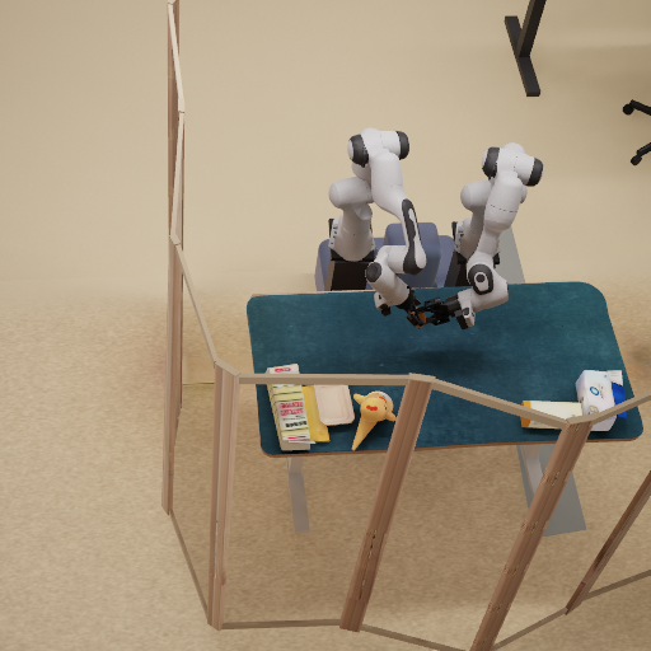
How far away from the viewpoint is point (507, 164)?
4.405 m

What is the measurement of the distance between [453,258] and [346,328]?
65.0cm

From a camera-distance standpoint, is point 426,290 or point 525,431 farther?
point 426,290

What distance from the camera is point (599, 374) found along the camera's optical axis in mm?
4638

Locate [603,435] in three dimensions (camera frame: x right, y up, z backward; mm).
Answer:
(1006, -398, -4602)

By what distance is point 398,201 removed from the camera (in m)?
4.324

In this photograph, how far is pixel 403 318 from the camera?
4.828m

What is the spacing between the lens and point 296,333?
473.8 centimetres

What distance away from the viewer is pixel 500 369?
4.731 meters

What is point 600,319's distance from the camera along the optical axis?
16.129 ft

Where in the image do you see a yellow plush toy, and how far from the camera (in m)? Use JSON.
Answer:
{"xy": [374, 403], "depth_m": 4.412}

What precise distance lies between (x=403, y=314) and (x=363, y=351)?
0.242 m

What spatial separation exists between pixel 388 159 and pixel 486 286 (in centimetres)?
57.8

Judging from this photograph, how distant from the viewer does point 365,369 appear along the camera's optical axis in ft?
15.329

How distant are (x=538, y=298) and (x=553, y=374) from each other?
1.172 ft

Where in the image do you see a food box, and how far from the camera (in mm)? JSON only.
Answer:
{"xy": [342, 411], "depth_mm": 4520}

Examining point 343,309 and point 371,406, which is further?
point 343,309

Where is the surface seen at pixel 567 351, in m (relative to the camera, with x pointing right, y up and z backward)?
(0.917, -0.099, -4.810)
